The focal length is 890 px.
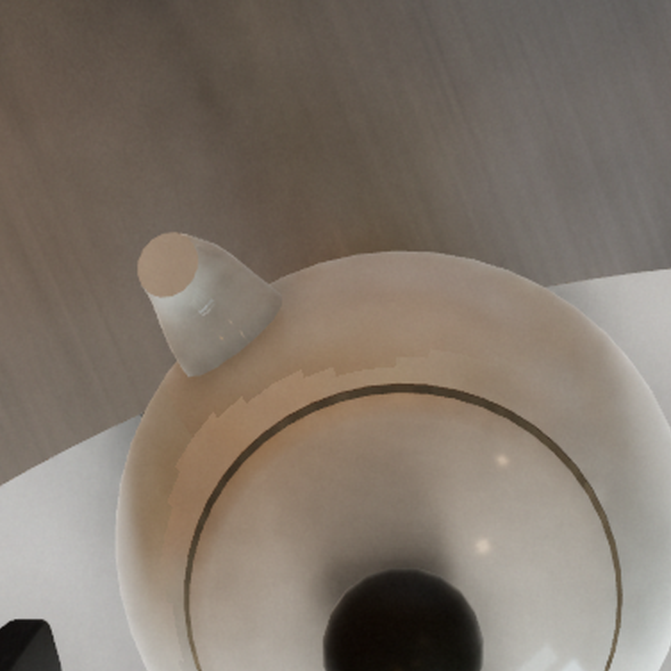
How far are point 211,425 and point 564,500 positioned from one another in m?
0.041

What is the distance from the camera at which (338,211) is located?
2.953 ft

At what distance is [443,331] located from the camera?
0.104m

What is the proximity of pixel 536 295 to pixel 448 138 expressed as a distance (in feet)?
2.624

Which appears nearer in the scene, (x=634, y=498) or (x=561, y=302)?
(x=634, y=498)

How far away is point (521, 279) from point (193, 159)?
82.1 cm

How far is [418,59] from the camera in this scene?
0.893 metres

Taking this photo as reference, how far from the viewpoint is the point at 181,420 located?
0.361 feet

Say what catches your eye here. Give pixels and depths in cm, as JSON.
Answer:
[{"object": "white teapot", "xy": [486, 348], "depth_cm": 10.2}]

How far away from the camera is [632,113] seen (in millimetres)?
876

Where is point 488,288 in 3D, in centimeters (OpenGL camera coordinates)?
(2.0, 0.6, -11.4)

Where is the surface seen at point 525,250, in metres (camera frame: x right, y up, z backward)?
(0.188, 0.084, -0.886)

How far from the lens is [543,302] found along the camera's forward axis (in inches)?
4.58

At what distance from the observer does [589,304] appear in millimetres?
151

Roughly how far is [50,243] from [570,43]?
0.543 m

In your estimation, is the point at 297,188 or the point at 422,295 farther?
the point at 297,188

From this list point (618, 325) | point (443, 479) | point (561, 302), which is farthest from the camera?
point (618, 325)

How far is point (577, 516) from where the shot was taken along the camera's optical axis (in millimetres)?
93
